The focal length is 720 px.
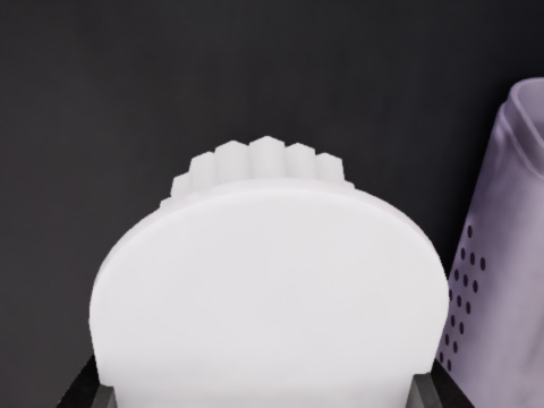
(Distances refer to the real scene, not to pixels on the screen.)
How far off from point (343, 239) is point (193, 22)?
0.350 ft

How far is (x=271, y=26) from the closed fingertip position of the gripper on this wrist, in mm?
94

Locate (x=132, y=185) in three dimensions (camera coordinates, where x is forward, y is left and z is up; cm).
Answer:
(20.7, 4.0, 0.5)

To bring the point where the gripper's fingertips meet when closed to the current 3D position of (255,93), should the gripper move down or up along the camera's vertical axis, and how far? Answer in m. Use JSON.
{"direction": "up", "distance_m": 0.056}

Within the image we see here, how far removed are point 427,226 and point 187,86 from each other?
87mm

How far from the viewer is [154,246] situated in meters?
0.083

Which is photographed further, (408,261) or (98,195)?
(98,195)

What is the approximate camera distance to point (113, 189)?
207 millimetres

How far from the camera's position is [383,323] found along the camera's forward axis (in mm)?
96

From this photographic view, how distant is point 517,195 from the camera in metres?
0.174

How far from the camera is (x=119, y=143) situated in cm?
19.7

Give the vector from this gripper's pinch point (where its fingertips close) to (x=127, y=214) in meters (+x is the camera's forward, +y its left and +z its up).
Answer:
(0.097, 0.041, 0.024)

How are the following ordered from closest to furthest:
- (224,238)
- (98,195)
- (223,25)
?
(224,238), (223,25), (98,195)

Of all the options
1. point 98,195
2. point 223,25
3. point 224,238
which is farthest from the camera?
point 98,195

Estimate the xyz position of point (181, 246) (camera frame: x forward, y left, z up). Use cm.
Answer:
(8.4, 1.0, -0.5)

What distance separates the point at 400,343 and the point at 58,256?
150 millimetres

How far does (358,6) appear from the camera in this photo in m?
0.176

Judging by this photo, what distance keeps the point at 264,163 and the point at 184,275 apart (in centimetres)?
2.0

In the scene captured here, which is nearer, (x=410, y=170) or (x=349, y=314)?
(x=349, y=314)

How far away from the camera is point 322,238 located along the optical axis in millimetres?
85

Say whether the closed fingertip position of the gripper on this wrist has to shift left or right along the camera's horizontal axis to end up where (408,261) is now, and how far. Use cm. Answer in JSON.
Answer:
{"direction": "right", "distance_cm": 1.8}

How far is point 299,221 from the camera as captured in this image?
0.083 m

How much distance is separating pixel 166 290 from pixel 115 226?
13.2 centimetres

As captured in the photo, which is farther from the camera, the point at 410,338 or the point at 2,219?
the point at 2,219

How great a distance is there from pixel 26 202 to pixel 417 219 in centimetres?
11.7

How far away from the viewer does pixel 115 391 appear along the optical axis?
3.97 inches

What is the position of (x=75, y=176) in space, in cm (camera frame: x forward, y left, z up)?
(20.3, 5.6, 0.8)
